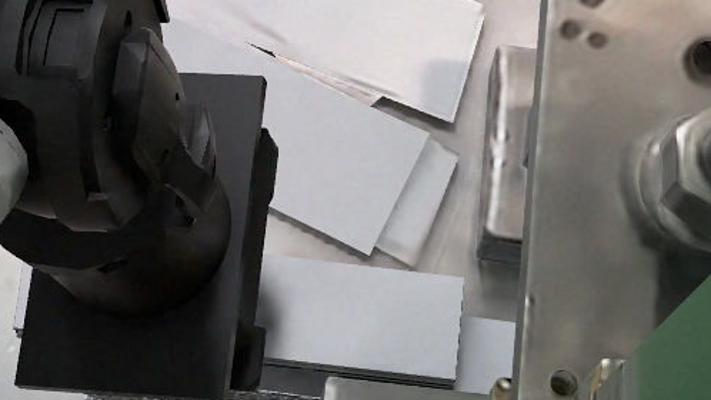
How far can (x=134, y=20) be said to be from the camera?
19.74 inches

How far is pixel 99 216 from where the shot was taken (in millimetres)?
487

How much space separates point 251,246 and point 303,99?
0.200 m

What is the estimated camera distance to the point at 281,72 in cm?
82.9

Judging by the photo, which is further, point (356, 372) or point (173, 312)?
point (356, 372)

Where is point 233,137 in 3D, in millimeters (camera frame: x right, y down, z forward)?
(-37, -19, 624)

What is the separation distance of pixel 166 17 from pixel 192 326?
121 mm

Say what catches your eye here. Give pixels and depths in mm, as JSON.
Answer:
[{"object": "loose grey metal strips", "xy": [329, 16], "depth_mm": 839}]

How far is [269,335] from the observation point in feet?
2.296

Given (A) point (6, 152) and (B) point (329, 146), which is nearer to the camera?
(A) point (6, 152)

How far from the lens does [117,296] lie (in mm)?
586

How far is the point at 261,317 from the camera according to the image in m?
0.701

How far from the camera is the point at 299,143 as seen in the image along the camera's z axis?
32.39 inches

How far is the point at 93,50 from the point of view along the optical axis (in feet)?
1.554

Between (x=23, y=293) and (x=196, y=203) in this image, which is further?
(x=23, y=293)

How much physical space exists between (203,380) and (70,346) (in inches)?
1.70

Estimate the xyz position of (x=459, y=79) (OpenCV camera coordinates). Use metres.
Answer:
(0.042, -0.049, 0.835)

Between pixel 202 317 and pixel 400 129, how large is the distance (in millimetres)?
235
